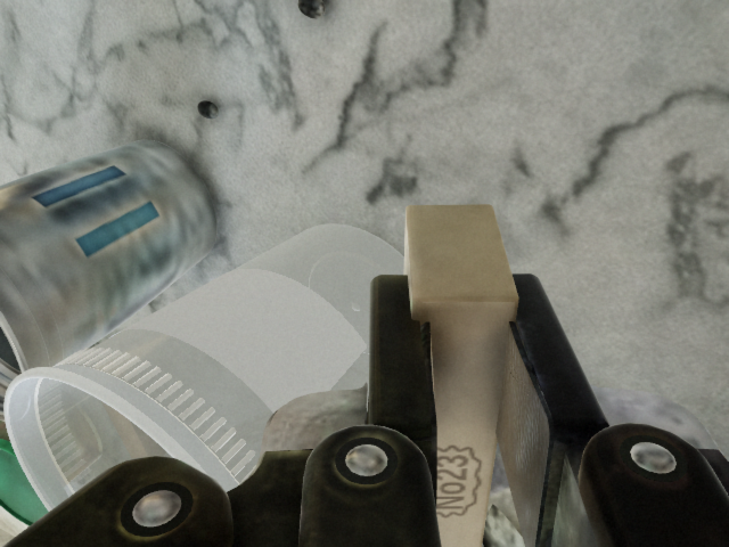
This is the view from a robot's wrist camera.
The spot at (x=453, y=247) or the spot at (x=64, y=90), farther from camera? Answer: The spot at (x=64, y=90)
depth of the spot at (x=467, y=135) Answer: 0.245m
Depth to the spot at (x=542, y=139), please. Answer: 0.231m
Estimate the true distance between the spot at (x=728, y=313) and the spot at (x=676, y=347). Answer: 0.023m
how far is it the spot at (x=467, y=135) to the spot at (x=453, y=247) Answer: 0.156m
